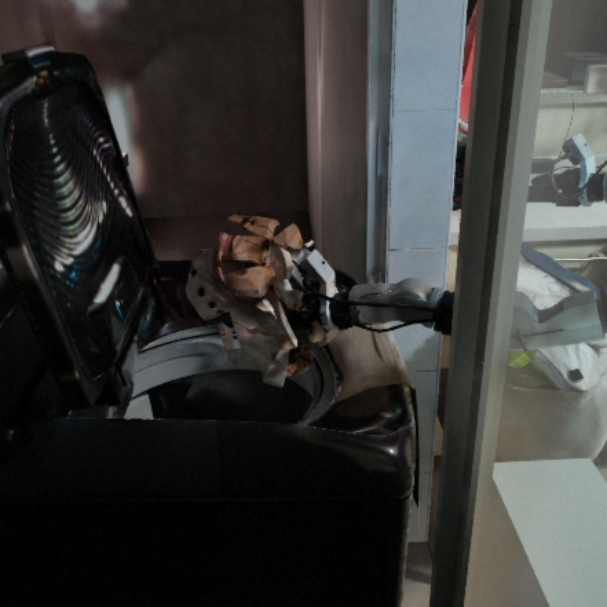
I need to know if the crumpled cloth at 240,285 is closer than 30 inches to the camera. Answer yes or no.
no
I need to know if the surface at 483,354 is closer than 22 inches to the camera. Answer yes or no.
no
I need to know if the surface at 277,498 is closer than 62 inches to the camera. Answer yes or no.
yes
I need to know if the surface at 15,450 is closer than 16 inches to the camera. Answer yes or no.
no
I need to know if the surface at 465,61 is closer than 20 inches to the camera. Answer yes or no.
no
